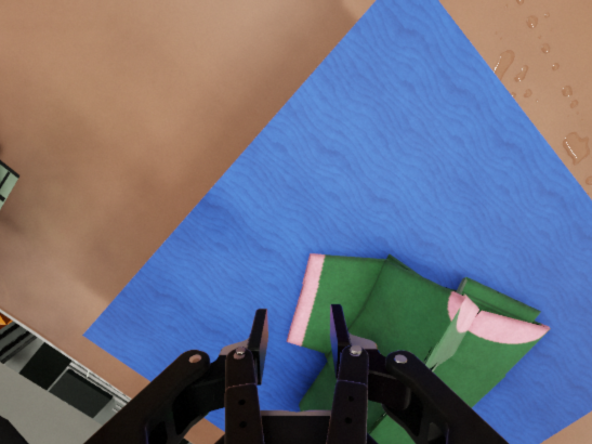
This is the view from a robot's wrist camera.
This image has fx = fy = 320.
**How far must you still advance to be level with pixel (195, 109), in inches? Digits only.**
9.0

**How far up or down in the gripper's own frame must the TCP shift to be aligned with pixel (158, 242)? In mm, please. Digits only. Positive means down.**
34

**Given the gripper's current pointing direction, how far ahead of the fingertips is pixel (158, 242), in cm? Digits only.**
22.7

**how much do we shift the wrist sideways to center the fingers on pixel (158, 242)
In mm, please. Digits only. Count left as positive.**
185

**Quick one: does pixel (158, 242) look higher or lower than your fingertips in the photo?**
higher

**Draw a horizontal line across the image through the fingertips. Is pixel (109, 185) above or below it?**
above

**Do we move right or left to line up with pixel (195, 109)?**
left

